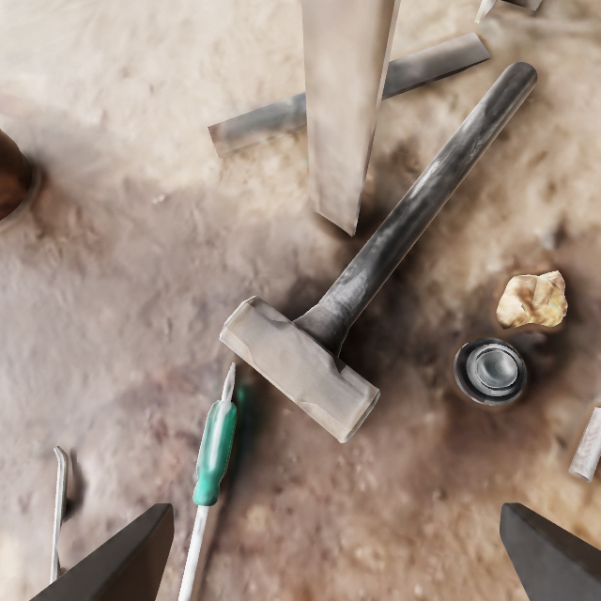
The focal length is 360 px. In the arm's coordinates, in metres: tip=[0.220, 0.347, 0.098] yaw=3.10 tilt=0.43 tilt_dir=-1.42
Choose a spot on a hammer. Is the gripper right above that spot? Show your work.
Hammer: at (281, 343)
Where the gripper would land: (335, 449)
Offset right in the picture ≈ -0.031 m
Offset up in the picture ≈ 0.064 m
Picture right, in the arm's axes = (cos(yaw), sin(yaw)) = (cos(3.10), sin(3.10)) = (-0.999, 0.042)
Picture up, in the arm's axes = (-sin(yaw), cos(yaw)) = (-0.042, -0.999)
Move = offset right × picture right + offset up × picture up = -0.031 × (-0.999, 0.042) + 0.064 × (-0.042, -0.999) = (0.028, -0.065) m
Target = tip + move = (0.220, 0.347) + (0.028, -0.065) = (0.248, 0.282) m
Length of the move = √(0.028² + (-0.065)²) = 0.071 m
Lined up (within 0.02 m)? 0.071 ≥ 0.02, so no
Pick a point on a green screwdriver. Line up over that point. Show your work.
Green screwdriver: at (211, 440)
Where the gripper would land: (335, 449)
Offset right in the picture ≈ -0.076 m
Offset up in the picture ≈ 0.007 m
Picture right, in the arm's axes = (cos(yaw), sin(yaw)) = (cos(3.10), sin(3.10)) = (-0.999, 0.042)
Picture up, in the arm's axes = (-sin(yaw), cos(yaw)) = (-0.042, -0.999)
Move = offset right × picture right + offset up × picture up = -0.076 × (-0.999, 0.042) + 0.007 × (-0.042, -0.999) = (0.076, -0.010) m
Target = tip + move = (0.220, 0.347) + (0.076, -0.010) = (0.296, 0.337) m
Length of the move = √(0.076² + (-0.010)²) = 0.077 m
Lined up before moving (within 0.02 m)? 0.077 ≥ 0.02, so no
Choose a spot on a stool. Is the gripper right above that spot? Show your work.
Stool: at (357, 56)
Where the gripper would land: (335, 449)
Offset right in the picture ≈ 0.012 m
Offset up in the picture ≈ 0.160 m
Picture right, in the arm's axes = (cos(yaw), sin(yaw)) = (cos(3.10), sin(3.10)) = (-0.999, 0.042)
Picture up, in the arm's axes = (-sin(yaw), cos(yaw)) = (-0.042, -0.999)
Move = offset right × picture right + offset up × picture up = 0.012 × (-0.999, 0.042) + 0.160 × (-0.042, -0.999) = (-0.019, -0.159) m
Target = tip + move = (0.220, 0.347) + (-0.019, -0.159) = (0.201, 0.188) m
Length of the move = √((-0.019)² + (-0.159)²) = 0.160 m
Lined up (within 0.02 m)? 0.160 ≥ 0.02, so no
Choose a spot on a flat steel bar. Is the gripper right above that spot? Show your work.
Flat steel bar: at (397, 70)
Where the gripper would land: (335, 449)
Offset right in the picture ≈ 0.062 m
Offset up in the picture ≈ 0.302 m
Picture right, in the arm's axes = (cos(yaw), sin(yaw)) = (cos(3.10), sin(3.10)) = (-0.999, 0.042)
Picture up, in the arm's axes = (-sin(yaw), cos(yaw)) = (-0.042, -0.999)
Move = offset right × picture right + offset up × picture up = 0.062 × (-0.999, 0.042) + 0.302 × (-0.042, -0.999) = (-0.075, -0.299) m
Target = tip + move = (0.220, 0.347) + (-0.075, -0.299) = (0.145, 0.048) m
Length of the move = √((-0.075)² + (-0.299)²) = 0.308 m
Lined up (within 0.02 m)? 0.308 ≥ 0.02, so no
